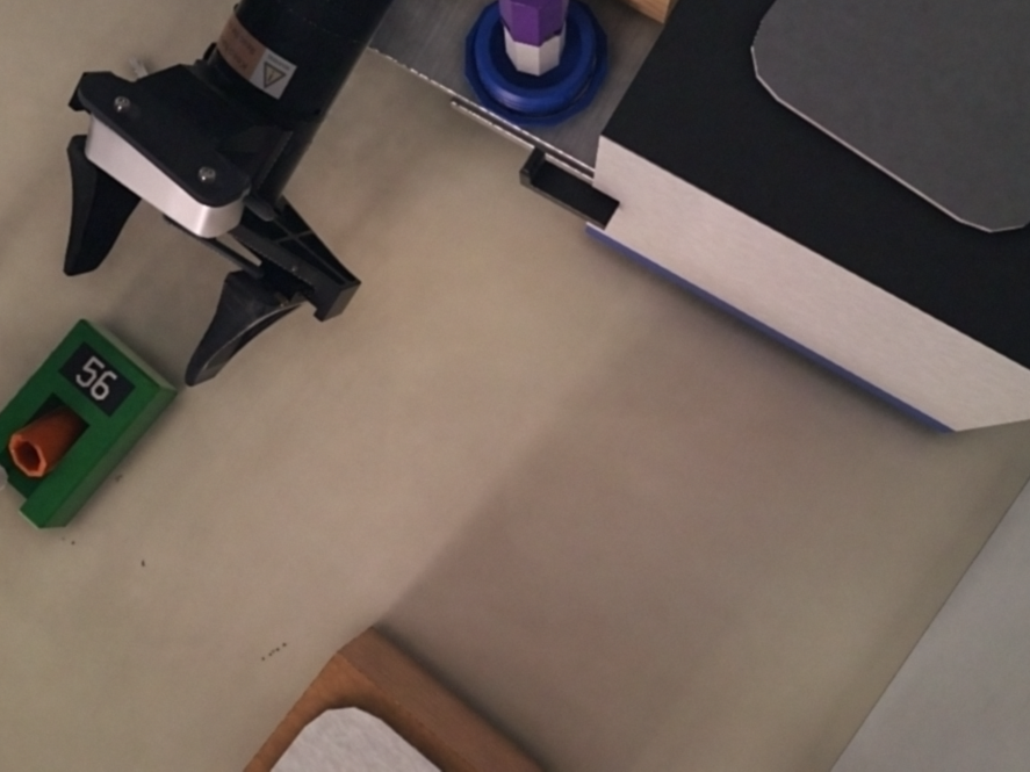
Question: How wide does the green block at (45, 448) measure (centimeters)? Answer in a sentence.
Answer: The width of the green block at (45, 448) is 6.2 cm.

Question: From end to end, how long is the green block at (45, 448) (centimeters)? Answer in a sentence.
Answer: The estimate for the length of the green block at (45, 448) is 9.7 cm.

